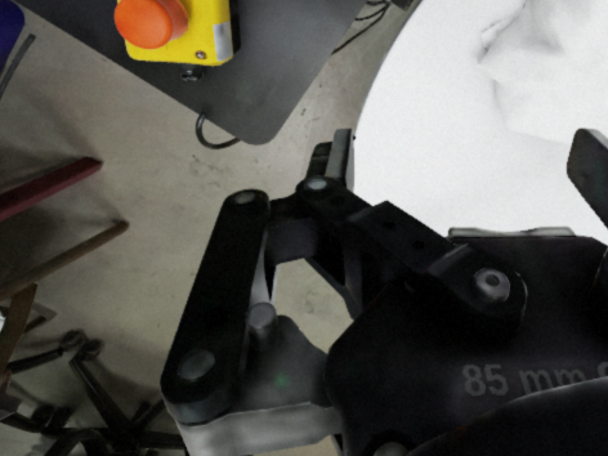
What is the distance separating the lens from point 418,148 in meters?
0.487

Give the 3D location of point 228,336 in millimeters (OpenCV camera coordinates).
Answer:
(-11, 17, 82)

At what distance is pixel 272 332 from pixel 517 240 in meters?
0.058

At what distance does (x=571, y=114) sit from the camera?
14.68 inches

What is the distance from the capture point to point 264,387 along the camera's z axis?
80 millimetres

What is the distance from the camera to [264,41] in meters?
0.376

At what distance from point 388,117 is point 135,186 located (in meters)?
1.114

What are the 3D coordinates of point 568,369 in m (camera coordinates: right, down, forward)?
(0.045, 0.023, 0.066)

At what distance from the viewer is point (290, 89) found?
0.397 meters

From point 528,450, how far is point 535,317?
0.042m

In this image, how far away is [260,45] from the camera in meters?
0.379

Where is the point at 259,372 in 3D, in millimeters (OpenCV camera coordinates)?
(-5, 24, 82)

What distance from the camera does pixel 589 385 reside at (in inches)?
1.61

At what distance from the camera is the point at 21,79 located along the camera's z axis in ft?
4.183

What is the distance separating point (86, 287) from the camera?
5.487 ft
